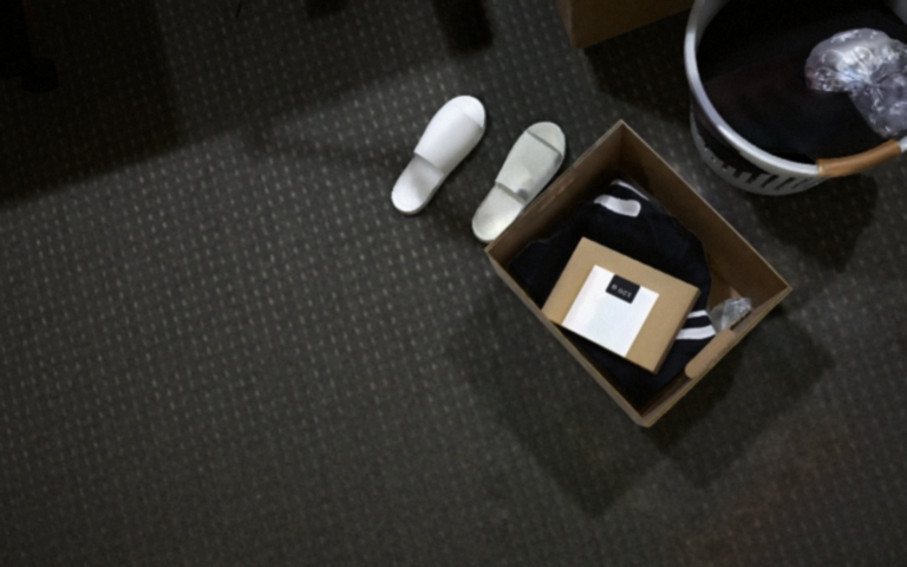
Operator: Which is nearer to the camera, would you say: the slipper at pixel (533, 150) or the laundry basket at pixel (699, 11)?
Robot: The laundry basket.
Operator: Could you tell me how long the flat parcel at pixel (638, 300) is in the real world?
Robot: 0.8ft.
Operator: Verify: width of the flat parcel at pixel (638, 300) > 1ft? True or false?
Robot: False.
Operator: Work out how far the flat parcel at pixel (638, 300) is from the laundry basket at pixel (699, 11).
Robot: 1.6ft.
